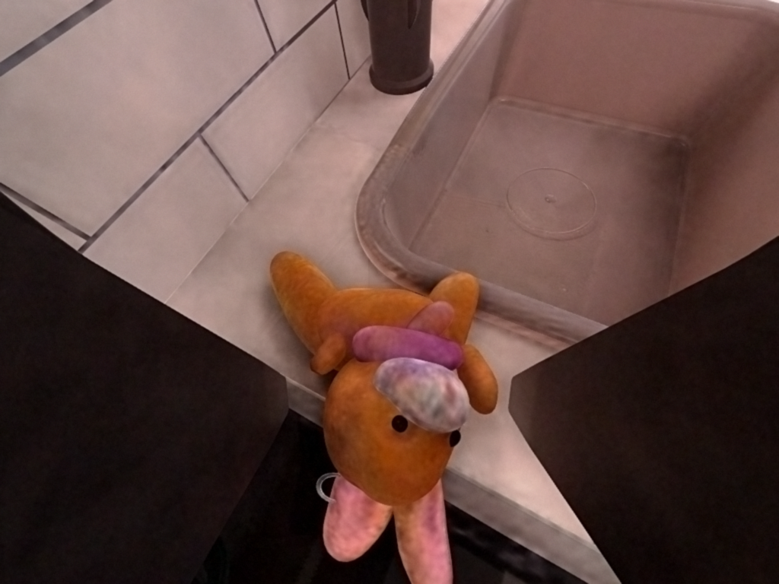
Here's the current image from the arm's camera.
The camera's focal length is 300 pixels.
gripper-frame offset to the spot at (335, 33) (cm; use signs: + is left and down and forward): [+3.0, -13.9, +10.1]
Vertical direction from the gripper's centerline to the spot at (496, 114) in wrist view: up
fingertip-to-spot at (755, 228) displacement (cm; use signs: + is left and down and forward): [-16.6, -4.5, +6.2]
depth to the spot at (496, 114) (cm): 24.8
L/R of the spot at (496, 114) w.r.t. gripper: right
